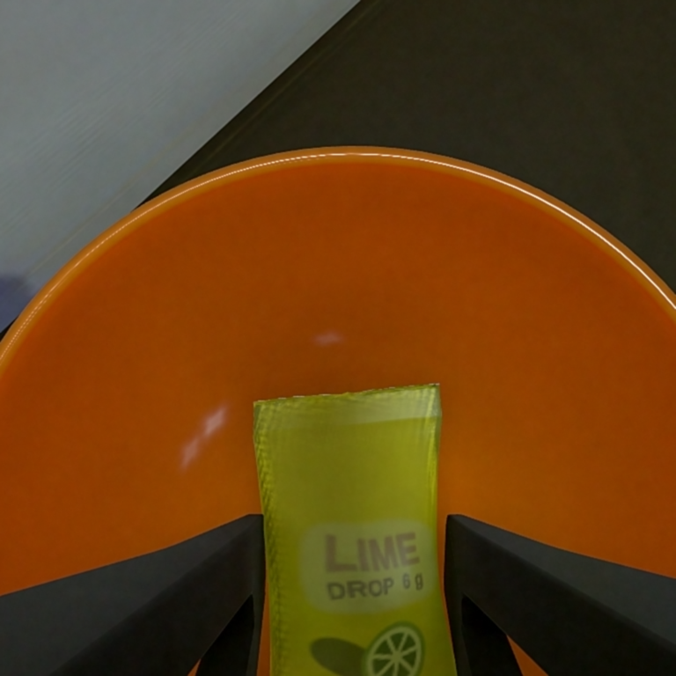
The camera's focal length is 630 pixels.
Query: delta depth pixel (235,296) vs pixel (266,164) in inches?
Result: It's 0.9 in farther away.
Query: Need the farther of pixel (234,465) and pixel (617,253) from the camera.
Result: It's pixel (234,465).
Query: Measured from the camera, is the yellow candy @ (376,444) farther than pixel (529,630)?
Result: Yes.
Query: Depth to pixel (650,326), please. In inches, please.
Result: About 3.9 in from the camera.
